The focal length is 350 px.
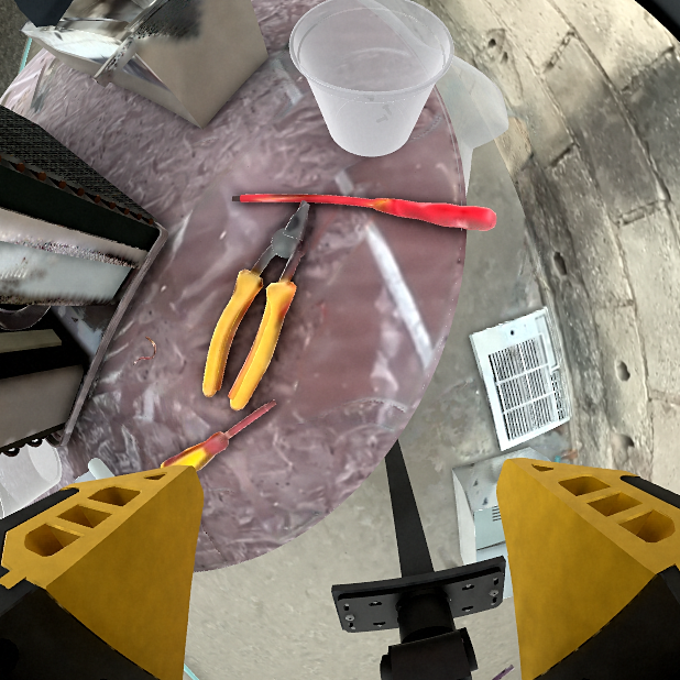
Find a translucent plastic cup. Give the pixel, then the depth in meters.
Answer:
(372, 74), 0.273 meters

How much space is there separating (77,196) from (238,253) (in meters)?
0.16

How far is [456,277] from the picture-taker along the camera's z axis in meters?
0.31

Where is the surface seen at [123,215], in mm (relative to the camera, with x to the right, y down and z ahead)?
(-192, -111, 253)

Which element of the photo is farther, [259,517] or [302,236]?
[259,517]

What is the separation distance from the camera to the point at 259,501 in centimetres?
33.8

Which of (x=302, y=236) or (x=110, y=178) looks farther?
(x=110, y=178)

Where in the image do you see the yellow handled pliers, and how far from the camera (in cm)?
(287,238), 30.3 cm

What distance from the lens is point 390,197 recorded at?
31.0 cm

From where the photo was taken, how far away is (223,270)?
32.4 centimetres

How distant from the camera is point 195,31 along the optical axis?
19.8 centimetres

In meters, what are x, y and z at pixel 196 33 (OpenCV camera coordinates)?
(-0.125, -0.269, 0.201)

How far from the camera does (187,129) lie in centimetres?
31.7

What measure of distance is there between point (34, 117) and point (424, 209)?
0.64m

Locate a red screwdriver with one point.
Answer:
(469, 222)

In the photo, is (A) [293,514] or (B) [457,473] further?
(B) [457,473]

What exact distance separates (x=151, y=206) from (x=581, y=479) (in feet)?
1.36

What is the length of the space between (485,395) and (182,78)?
43.32 inches

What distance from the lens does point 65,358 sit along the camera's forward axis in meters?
0.31

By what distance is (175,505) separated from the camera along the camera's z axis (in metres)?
0.07
